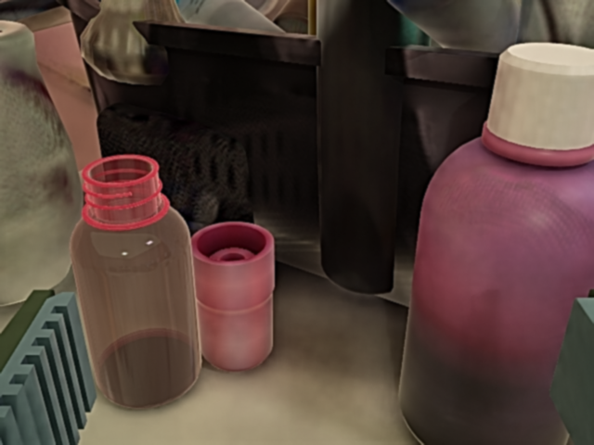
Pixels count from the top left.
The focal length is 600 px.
> How far off is the spot at [152, 135] from whoever took this picture? Give it in cm.
31.3 cm
> What depth would a depth sensor at the camera report for the spot at [18, 290]? Give it in cm.
27.7 cm
> which one closer to camera, the spot at [586, 271] or the spot at [458, 127]?
the spot at [586, 271]
> Give the depth of the spot at [24, 254] relative to the camera. Give it in cm.
26.5 cm
> Camera-to-spot at [581, 65] range? Give it in cm.
15.3 cm
> The spot at [578, 151] — depth? Give it in cm.
16.2 cm
